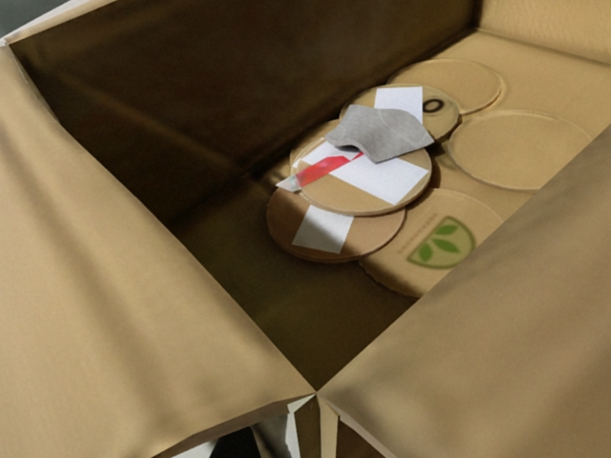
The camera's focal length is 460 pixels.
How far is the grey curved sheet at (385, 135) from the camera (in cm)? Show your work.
Real size ~ 4.5 cm
Endpoints: (331, 130), (434, 141)
Apparent size = sqrt((434 - 331)**2 + (141 - 130)**2) = 104 px
Depth = focal length * real size / apparent size = 460 * 4.5 / 104 = 19.9 cm
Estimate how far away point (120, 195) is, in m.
0.07
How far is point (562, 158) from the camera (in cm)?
18.4
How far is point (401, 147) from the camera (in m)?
0.19
